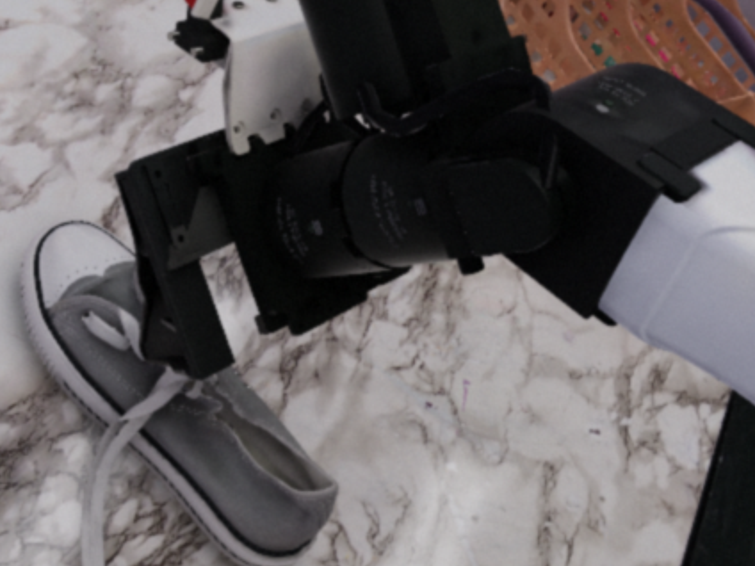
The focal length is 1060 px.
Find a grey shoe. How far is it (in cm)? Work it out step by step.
Location: (209, 442)
Endpoints: (191, 517), (288, 429)
Apparent size = sqrt((288 - 191)**2 + (517 - 429)**2) = 131 px
Actual size ~ 7.7 cm
Depth = focal length * actual size / apparent size = 1060 * 7.7 / 131 = 62.3 cm
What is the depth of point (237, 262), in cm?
75.5
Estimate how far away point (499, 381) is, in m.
0.780
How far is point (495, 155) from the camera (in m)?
0.345
